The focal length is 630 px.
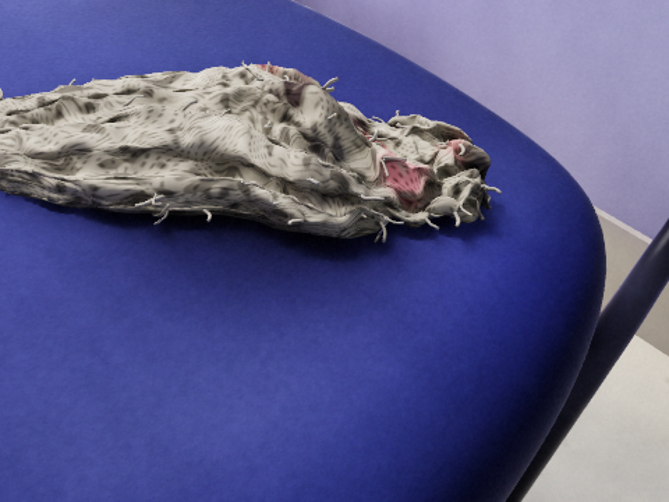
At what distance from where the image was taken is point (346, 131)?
28.4cm

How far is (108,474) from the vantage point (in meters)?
0.180

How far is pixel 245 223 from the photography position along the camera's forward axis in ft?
0.847

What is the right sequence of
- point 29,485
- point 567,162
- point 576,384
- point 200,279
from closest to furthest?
point 29,485 → point 200,279 → point 576,384 → point 567,162

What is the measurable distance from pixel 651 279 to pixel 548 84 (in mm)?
505

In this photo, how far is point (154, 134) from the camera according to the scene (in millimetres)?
256

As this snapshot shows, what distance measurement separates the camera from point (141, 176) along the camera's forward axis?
249mm

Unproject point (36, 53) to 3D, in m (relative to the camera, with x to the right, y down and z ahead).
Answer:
(-0.153, -0.101, 0.323)

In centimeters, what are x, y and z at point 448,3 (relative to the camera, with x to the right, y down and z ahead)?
(15.0, -32.7, 83.0)

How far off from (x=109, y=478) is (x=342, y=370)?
0.268 feet

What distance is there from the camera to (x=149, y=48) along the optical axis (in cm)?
34.4

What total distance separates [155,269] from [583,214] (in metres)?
0.211

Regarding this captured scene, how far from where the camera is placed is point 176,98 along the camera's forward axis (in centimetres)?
28.6

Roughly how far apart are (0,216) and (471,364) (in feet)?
0.610

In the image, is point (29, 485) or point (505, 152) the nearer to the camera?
point (29, 485)

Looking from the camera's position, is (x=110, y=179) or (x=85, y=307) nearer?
(x=85, y=307)

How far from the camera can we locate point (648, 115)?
72.6 centimetres
